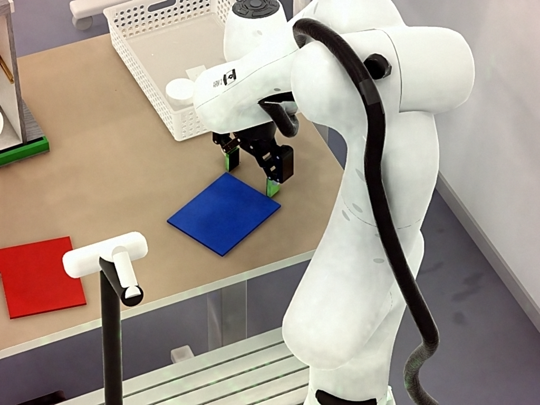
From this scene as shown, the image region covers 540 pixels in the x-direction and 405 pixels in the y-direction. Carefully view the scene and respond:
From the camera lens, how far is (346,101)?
197.3 cm

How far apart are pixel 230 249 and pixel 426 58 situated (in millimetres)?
652

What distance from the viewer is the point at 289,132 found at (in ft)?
7.803

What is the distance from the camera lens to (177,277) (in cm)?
251.3

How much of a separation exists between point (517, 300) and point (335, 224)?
165.5cm

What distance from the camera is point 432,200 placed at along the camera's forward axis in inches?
153.23

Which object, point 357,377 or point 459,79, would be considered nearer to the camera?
point 459,79

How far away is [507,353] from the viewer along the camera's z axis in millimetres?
3578

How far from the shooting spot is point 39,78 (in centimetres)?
282.0

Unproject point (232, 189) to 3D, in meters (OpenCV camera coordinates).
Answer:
(-0.059, -0.021, 2.636)

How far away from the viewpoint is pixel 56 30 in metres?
4.304

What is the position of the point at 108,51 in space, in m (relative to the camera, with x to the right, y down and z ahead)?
(-0.272, -0.254, 2.869)

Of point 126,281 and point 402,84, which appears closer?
point 126,281

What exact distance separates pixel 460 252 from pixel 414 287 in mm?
1723

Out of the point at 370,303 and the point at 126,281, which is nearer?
the point at 126,281

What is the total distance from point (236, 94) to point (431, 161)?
14.73 inches

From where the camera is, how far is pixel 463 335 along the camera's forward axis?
11.850 feet
